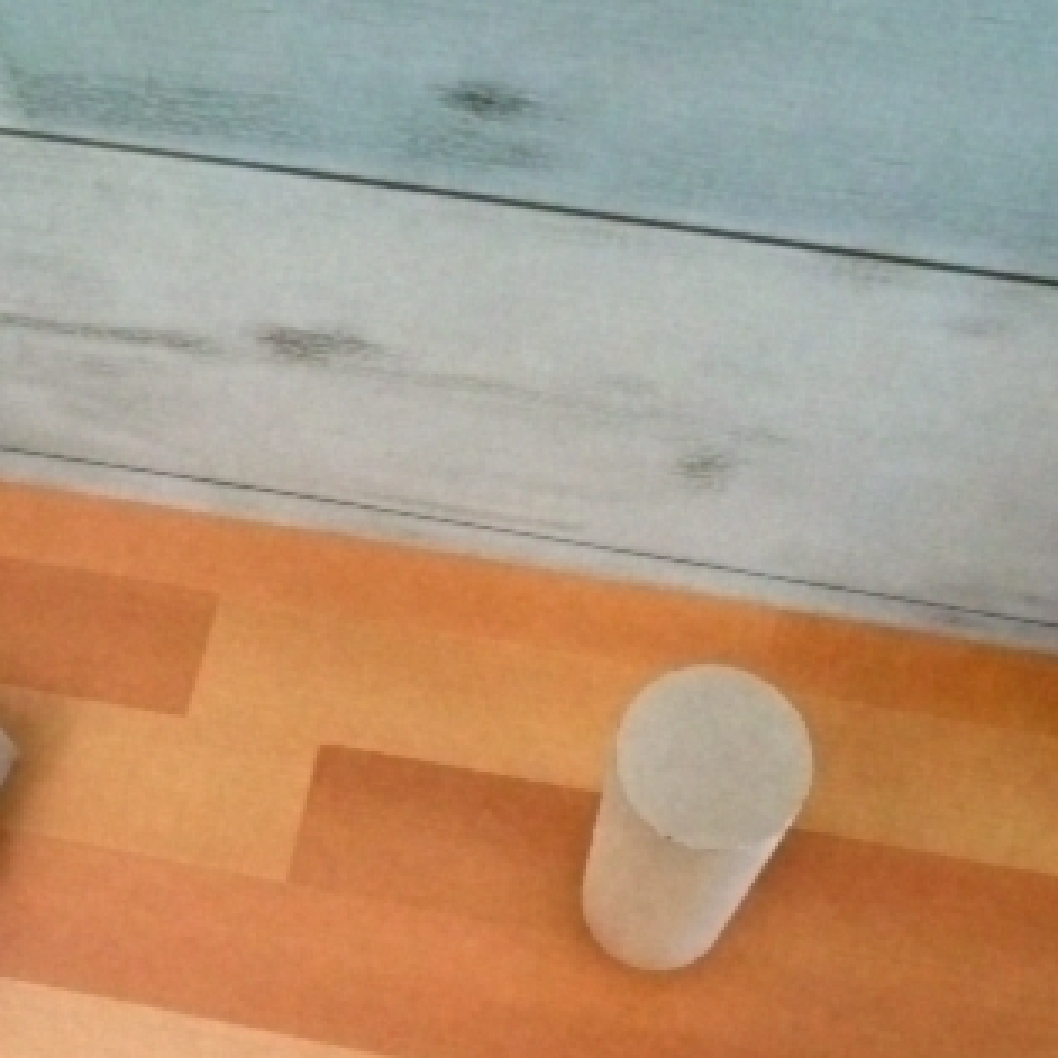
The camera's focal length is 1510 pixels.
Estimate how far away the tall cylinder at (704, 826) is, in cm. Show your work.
True span ≈ 2.7 cm
Opposite edges: (606, 777), (767, 858)
Span in the image = sqrt((767 - 606)^2 + (858 - 777)^2) = 180 px
Depth = focal length * true span / span in the image = 1510 * 2.7 / 180 = 22.7 cm
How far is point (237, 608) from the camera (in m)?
0.329
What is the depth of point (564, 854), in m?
0.306
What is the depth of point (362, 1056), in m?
0.291
